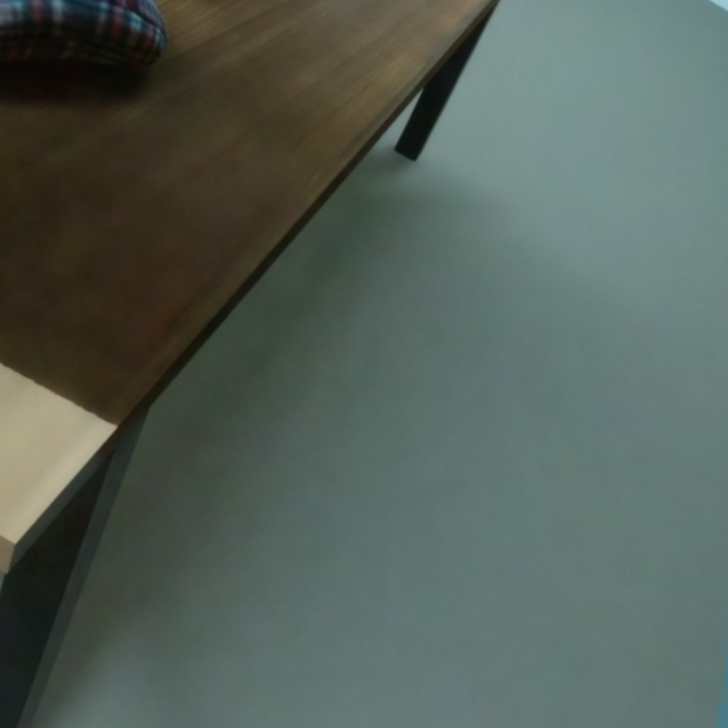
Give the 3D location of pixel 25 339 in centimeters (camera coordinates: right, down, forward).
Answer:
(-16.8, -1.2, 54.0)

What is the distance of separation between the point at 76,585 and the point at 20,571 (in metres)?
0.050

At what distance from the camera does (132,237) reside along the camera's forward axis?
2.027ft

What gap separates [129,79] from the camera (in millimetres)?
718

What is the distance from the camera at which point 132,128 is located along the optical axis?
68.4 centimetres

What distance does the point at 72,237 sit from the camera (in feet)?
1.968

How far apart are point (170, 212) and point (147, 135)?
0.071 meters

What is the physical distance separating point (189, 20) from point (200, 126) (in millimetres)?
127

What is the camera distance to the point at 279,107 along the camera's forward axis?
762 mm

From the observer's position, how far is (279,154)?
28.52 inches

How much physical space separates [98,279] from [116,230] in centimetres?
4.3

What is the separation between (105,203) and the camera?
62.8 cm

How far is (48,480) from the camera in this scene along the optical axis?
0.490 m

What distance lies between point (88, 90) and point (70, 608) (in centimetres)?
42.9

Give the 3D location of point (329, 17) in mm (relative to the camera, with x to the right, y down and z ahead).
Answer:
(-28, -279, 876)

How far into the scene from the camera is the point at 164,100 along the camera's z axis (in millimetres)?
717

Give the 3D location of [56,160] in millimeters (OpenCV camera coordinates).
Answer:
(-180, -119, 638)

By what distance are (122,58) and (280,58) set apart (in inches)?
5.93
